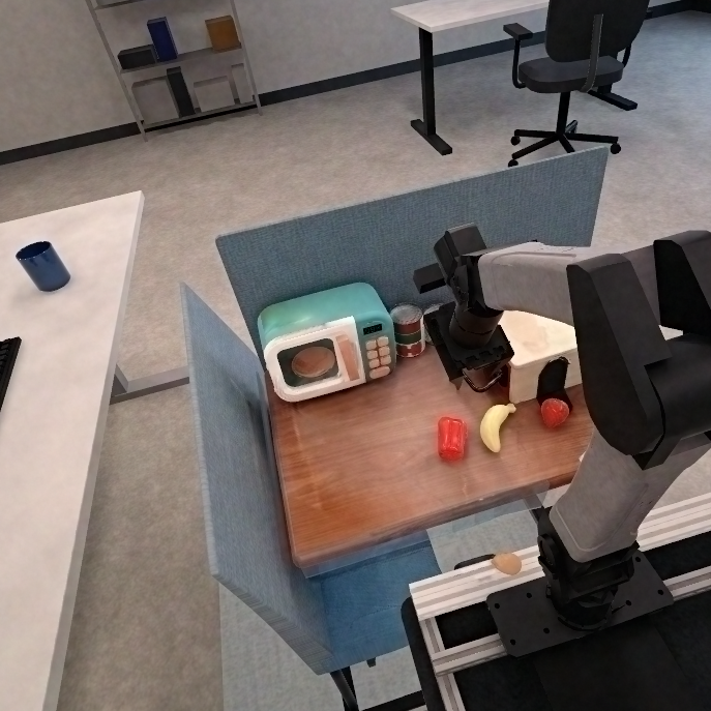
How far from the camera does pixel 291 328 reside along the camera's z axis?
0.817 m

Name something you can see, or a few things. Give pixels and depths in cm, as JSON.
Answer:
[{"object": "yellow banana", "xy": [497, 411], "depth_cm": 79.2}, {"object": "mug", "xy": [38, 265], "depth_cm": 117.2}, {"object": "teal toy microwave", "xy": [310, 339], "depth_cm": 81.6}, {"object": "red bell pepper", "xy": [454, 436], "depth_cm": 75.5}]

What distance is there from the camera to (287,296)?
0.892 meters

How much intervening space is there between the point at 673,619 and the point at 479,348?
15.54 inches

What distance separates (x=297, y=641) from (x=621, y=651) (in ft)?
1.353

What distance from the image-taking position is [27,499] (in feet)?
2.528

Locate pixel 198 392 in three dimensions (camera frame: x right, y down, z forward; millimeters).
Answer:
(-236, 56, 760)

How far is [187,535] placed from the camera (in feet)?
4.925

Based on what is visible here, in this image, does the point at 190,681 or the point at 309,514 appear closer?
the point at 309,514

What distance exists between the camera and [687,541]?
0.658m

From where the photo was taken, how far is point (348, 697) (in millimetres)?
1037

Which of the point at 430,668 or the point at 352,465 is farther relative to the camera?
the point at 352,465

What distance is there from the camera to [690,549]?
0.651 meters

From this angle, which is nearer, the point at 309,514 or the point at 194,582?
the point at 309,514

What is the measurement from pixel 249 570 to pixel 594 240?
2231 millimetres

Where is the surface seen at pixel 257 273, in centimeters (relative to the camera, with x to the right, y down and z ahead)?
(-16.5, -13.7, 84.9)

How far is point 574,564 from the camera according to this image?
1.559ft

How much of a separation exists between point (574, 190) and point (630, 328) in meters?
0.696
